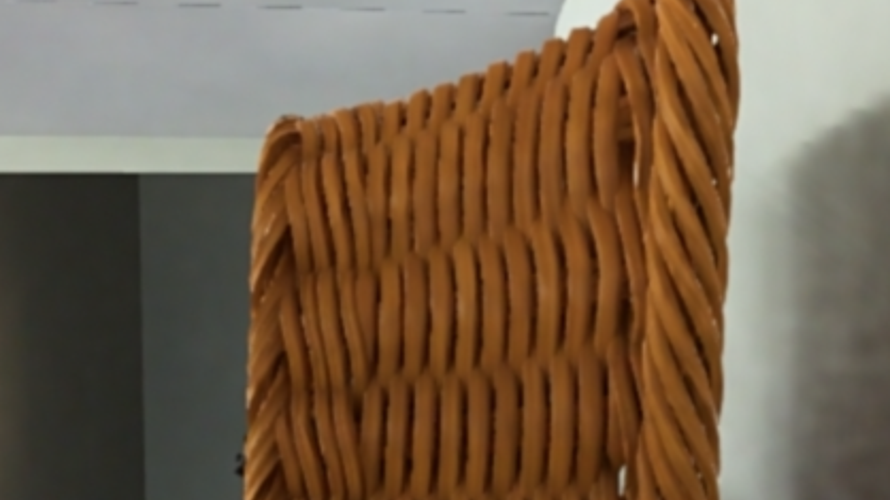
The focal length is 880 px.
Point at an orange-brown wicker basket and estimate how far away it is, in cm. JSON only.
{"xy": [488, 243], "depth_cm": 16.4}
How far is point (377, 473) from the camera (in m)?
0.168
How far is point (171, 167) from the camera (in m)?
1.733
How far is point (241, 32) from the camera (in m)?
0.876
